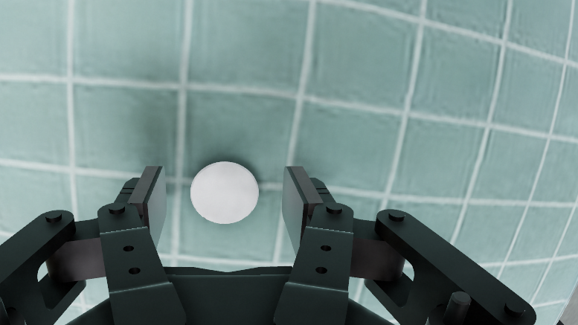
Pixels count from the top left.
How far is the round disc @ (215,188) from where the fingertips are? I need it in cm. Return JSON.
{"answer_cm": 0.8}
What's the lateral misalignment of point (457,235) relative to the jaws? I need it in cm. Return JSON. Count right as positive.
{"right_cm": 12.2}
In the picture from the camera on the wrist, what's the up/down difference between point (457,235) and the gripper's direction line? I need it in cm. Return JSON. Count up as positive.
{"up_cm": -3.4}
